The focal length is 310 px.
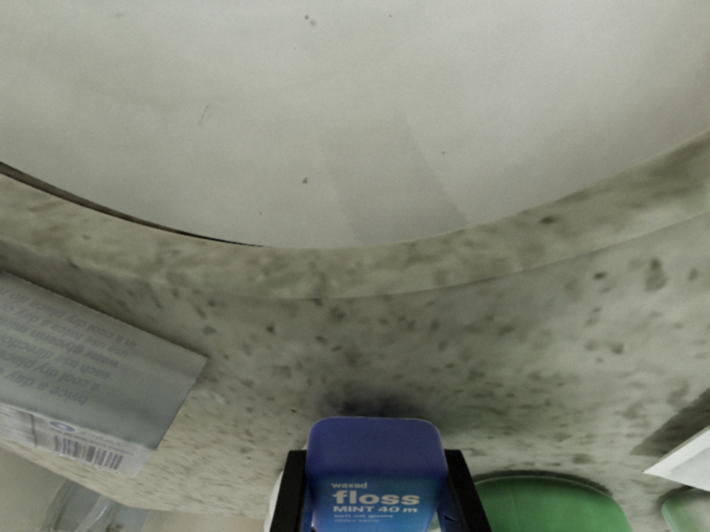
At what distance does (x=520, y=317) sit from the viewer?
0.242 ft

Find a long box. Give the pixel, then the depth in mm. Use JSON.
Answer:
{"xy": [62, 380], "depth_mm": 77}

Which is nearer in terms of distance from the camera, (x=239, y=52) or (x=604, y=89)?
(x=604, y=89)

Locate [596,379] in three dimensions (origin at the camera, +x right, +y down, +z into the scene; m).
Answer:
(0.066, 0.031, 0.085)

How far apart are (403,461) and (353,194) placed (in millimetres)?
84

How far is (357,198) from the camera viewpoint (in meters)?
0.109

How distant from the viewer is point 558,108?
0.324 feet

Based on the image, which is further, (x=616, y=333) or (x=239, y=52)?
(x=239, y=52)

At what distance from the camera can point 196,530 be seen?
137.5 cm

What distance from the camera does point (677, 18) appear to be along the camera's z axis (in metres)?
0.089

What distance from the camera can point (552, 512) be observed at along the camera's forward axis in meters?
0.113

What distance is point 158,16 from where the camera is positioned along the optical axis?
123mm

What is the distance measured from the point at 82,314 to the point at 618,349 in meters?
0.144

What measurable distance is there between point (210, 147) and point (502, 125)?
10.6 centimetres

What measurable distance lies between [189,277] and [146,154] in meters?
0.064

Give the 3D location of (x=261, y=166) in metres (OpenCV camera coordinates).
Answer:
(-0.036, -0.038, 0.117)

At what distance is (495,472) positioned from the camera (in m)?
0.131

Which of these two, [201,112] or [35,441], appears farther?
[201,112]
